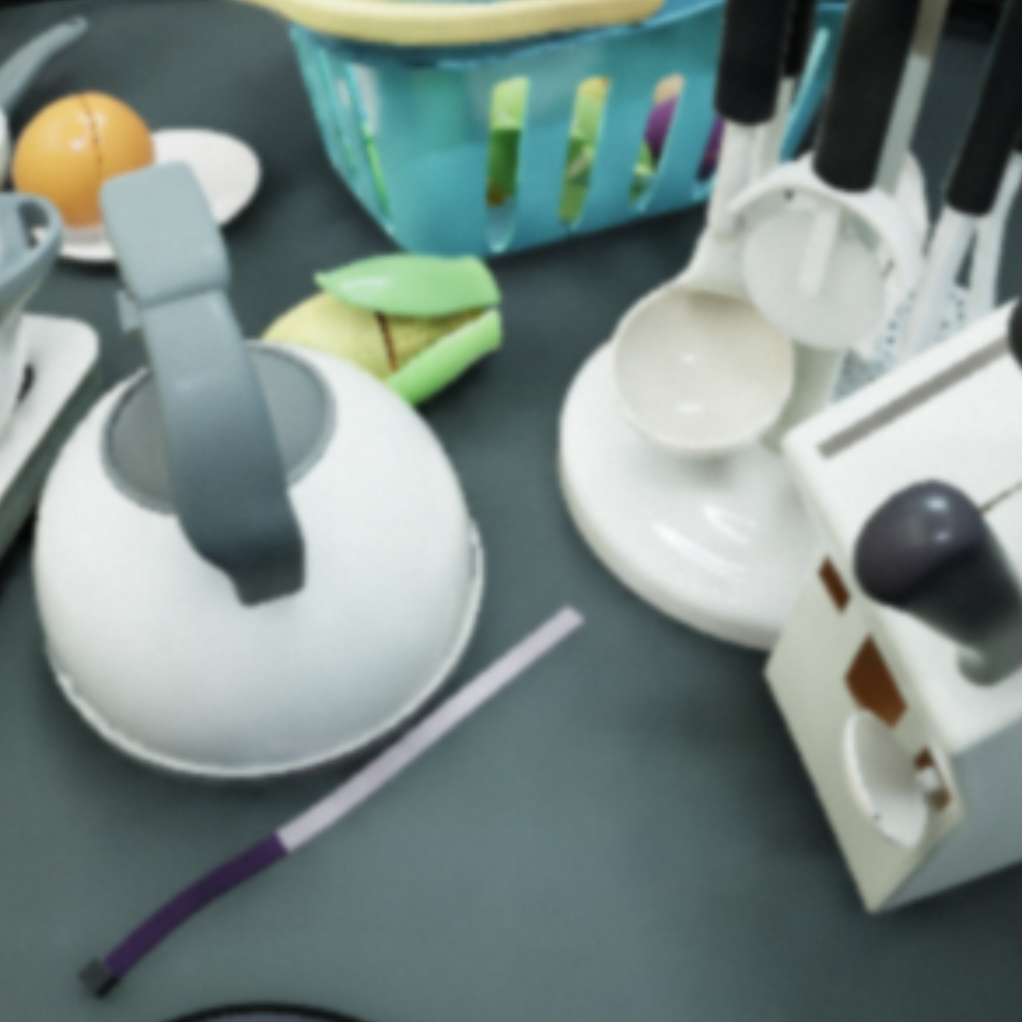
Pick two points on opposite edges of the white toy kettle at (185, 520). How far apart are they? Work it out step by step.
Actual size ≈ 10.6 cm
Opposite edges: (47, 650), (354, 364)
Size in pixels = √((354 - 47)² + (650 - 364)²) = 420 px
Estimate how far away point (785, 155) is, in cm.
39.8
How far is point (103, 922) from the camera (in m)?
0.245
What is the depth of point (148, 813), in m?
0.262
